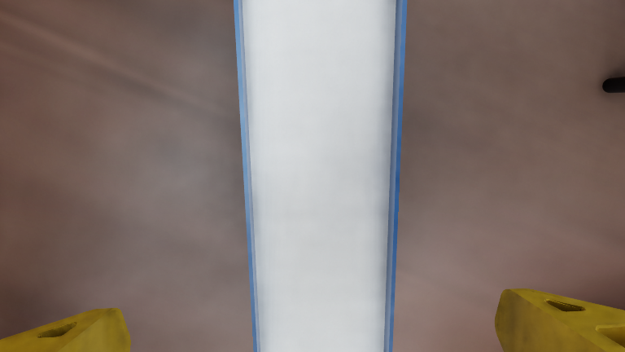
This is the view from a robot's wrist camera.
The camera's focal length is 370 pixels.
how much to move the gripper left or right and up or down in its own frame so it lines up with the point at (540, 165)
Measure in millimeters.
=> It's 171mm to the right and 37mm down.
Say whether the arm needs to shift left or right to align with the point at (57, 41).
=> Going by the photo, left.
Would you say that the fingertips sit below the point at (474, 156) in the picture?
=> Yes.
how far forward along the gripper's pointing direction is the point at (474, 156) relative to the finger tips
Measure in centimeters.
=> Close to 16.9cm.
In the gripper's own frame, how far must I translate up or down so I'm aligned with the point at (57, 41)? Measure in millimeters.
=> In the gripper's own frame, the vertical correction needed to align with the point at (57, 41) is 46mm up.
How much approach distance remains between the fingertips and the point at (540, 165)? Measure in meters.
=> About 0.167m.
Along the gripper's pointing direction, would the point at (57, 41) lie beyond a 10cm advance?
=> yes
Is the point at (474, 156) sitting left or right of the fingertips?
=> Right, no doubt.
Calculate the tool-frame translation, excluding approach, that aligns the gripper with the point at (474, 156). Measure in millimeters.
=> It's 122mm to the right and 30mm down in the gripper's frame.
